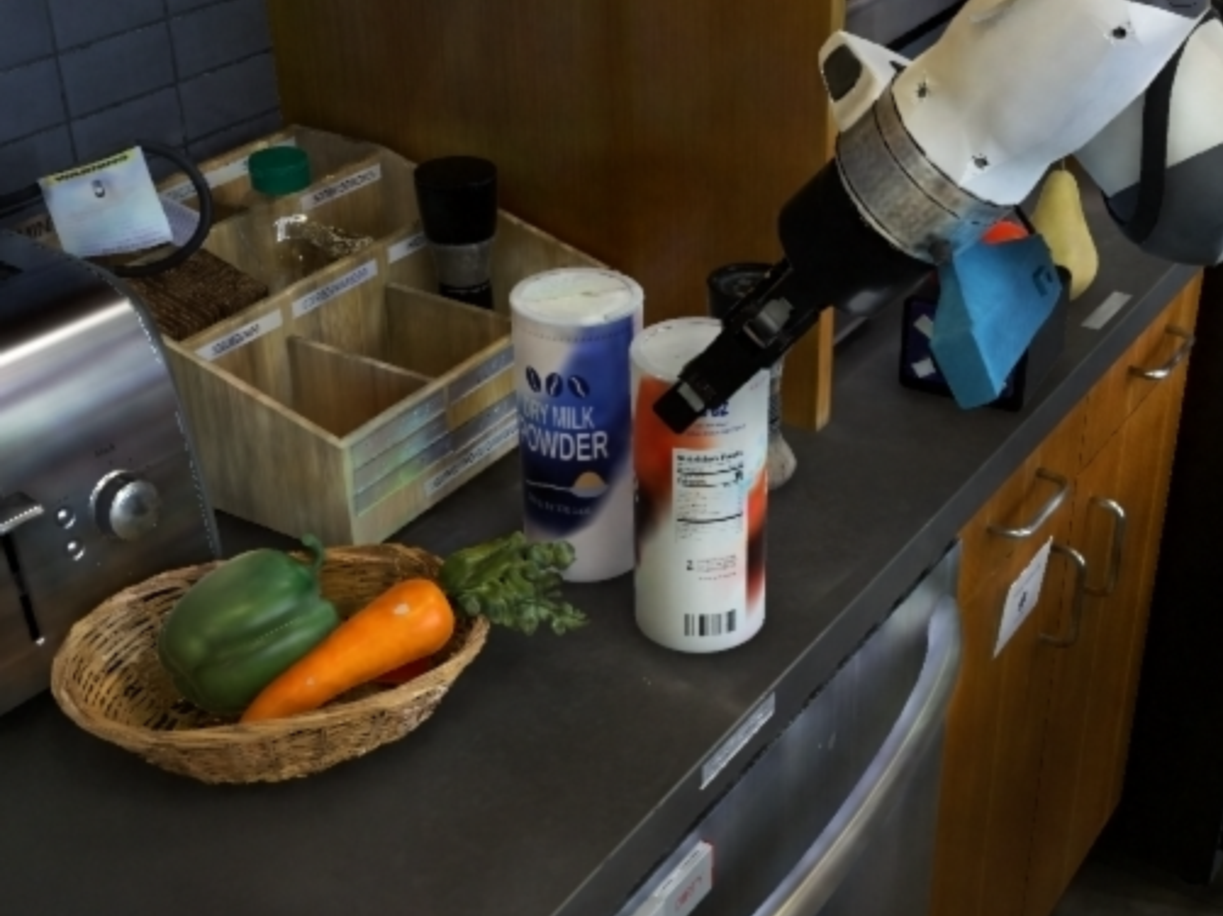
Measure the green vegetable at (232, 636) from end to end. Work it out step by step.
True span: about 11.1 cm
Edges: (175, 688), (324, 553)
Span in the image = sqrt((324 - 175)^2 + (688 - 553)^2) = 201 px
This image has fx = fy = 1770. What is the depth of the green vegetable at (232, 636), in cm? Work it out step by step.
Depth = focal length * true span / span in the image = 1770 * 11.1 / 201 = 97.7 cm
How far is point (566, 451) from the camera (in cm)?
104.0
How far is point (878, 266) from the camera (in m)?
0.869
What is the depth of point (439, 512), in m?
1.152
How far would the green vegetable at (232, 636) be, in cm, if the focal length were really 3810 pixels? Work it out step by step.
Depth = focal length * true span / span in the image = 3810 * 11.1 / 201 = 210.4 cm
